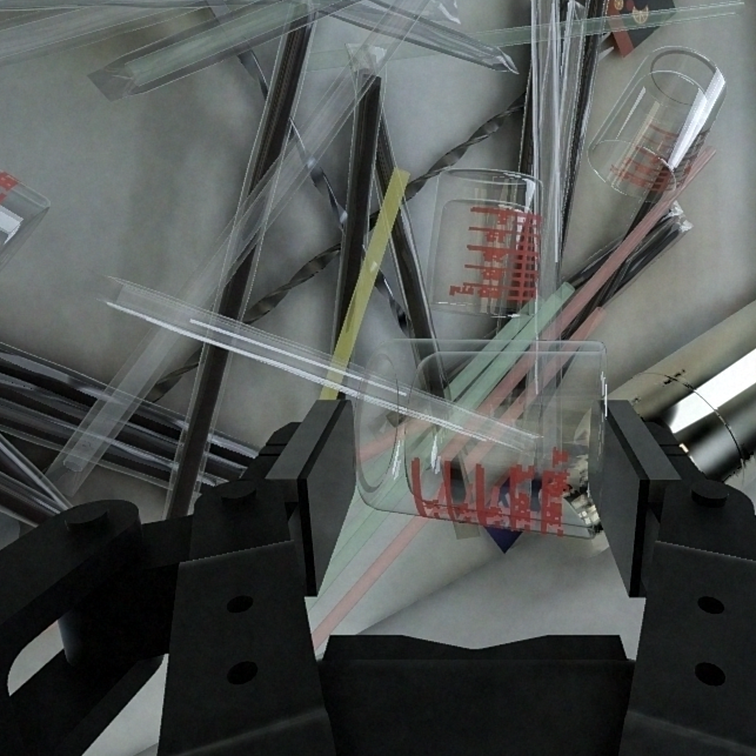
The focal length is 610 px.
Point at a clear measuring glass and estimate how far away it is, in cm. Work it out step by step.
Pixel: (547, 420)
Edges: (352, 431), (606, 440)
Apparent size = √((606 - 352)² + (440 - 431)²) = 254 px
Physical size ≈ 5.1 cm
Distance from the camera = focal length × physical size / apparent size = 610 × 5.1 / 254 = 12.2 cm
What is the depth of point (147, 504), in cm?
21.3
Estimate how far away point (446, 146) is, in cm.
24.4
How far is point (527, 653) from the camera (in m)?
0.063
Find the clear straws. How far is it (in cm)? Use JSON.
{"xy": [186, 318], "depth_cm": 18.0}
